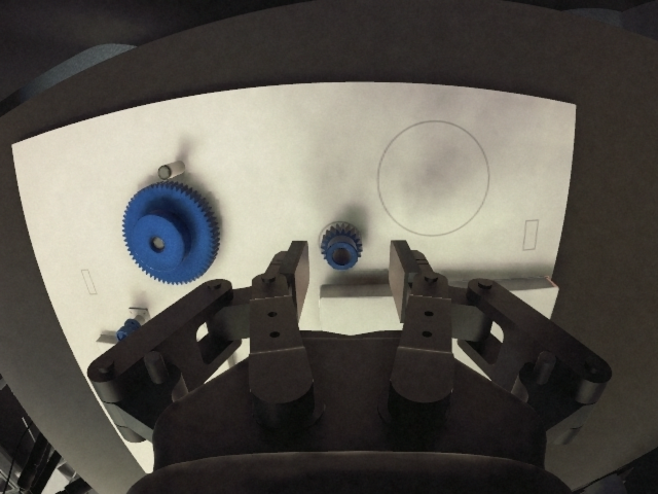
Depth reading at the large blue gear at 187,230? Don't use digits. Answer: one hundred seventy-two millimetres
Depth of the spot at pixel 167,74 from the viewer? Don't use digits. Answer: one hundred fifty-six millimetres
Estimate depth: the spot at pixel 434,94. Don't use digits. Answer: one hundred fifty-two millimetres
How much more depth does the spot at pixel 79,367 have than the spot at pixel 313,58? Don't use digits. Answer: ninety-four millimetres
Camera-to-spot at pixel 312,91 range? Don't use digits. Answer: one hundred fifty-four millimetres
Estimate the camera's range to the spot at pixel 304,37. Don't use digits. Answer: one hundred forty-nine millimetres
Less than 400 millimetres between the lens and the spot at pixel 107,167? Answer: yes
